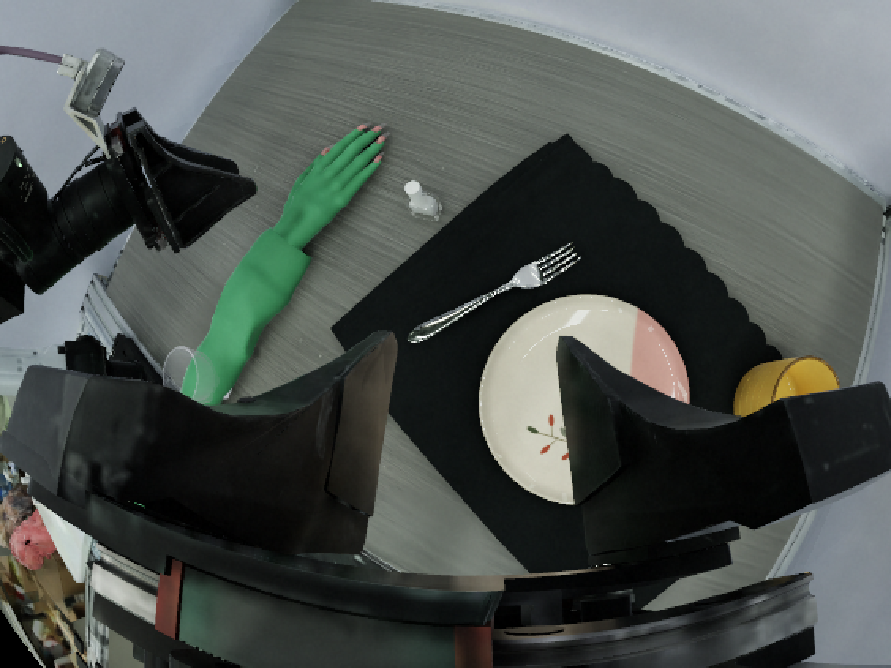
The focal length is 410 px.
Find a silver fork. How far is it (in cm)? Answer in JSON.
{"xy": [526, 278], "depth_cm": 41.8}
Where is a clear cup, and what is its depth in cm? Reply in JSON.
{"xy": [206, 370], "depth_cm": 38.1}
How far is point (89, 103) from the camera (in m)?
0.143
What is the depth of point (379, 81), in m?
0.521
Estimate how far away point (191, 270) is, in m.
0.488
